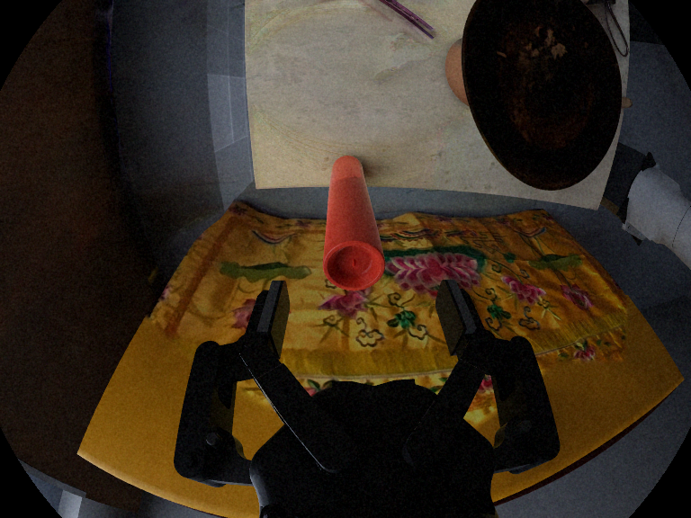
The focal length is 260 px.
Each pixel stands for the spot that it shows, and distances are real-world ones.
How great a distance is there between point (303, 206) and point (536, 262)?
0.76 meters

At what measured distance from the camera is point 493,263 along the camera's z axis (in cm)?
60.6

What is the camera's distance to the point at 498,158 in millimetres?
168

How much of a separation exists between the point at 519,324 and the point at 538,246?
376 millimetres

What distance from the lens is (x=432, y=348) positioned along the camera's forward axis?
0.42 m

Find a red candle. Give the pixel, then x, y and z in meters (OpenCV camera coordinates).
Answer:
(344, 260), at (-0.001, 0.001, 0.166)

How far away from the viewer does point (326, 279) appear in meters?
0.60

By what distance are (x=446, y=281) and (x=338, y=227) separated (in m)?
0.07

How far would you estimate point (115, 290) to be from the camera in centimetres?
73.1

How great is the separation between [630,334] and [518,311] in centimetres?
36.0

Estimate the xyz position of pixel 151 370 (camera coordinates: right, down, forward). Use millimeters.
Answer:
(-346, 200, 355)

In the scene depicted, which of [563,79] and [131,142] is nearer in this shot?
[563,79]

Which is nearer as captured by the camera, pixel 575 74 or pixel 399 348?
pixel 575 74

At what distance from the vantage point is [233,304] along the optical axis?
1.735 feet

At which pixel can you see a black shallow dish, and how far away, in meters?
(526, 104), 0.157 meters

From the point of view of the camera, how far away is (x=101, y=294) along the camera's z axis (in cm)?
65.1

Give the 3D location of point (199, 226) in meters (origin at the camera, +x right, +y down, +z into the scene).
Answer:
(-0.561, -0.126, 0.905)

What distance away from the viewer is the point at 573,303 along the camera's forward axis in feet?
1.55

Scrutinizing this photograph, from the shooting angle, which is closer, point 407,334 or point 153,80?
point 407,334
